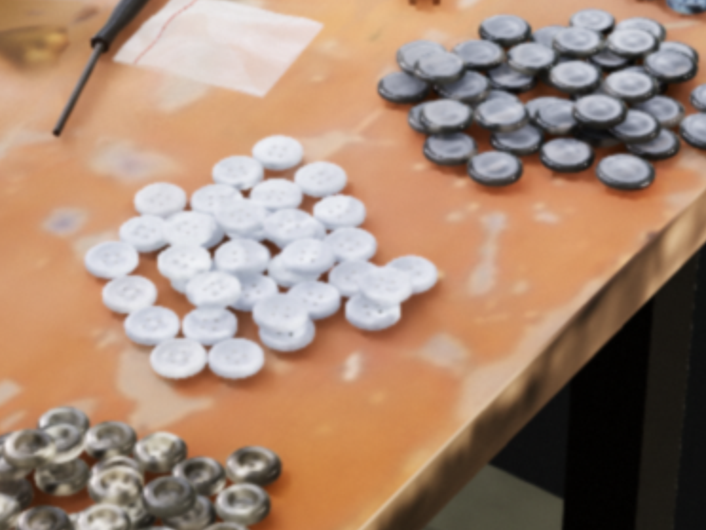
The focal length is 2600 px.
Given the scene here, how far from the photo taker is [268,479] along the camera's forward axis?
63.1 cm

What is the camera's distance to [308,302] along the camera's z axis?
0.686 m

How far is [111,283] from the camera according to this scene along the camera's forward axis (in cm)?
69.2

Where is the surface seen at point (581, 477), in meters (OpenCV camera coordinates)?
(0.110, 0.102, 1.262)

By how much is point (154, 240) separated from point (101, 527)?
0.116 meters

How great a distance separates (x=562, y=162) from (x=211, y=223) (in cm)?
10.1

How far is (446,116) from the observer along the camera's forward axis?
74.7 cm

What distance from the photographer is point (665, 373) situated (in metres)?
1.218

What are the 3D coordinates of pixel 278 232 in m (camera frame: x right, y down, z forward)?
(-0.020, -0.009, 0.704)

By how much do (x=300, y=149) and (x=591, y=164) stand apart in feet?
0.266

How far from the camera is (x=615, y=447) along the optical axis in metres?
1.237

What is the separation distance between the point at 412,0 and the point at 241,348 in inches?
6.82

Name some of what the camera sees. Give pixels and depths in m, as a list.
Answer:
- small clear zip bag (268, 42): 0.781 m

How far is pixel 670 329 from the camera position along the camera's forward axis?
1204 millimetres

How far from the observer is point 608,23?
2.592 ft
